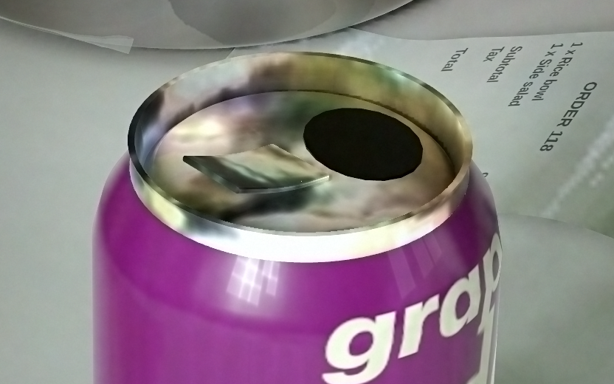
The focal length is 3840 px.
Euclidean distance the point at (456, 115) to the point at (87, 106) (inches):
9.6
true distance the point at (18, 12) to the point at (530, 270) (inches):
5.5
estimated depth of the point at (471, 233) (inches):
23.7
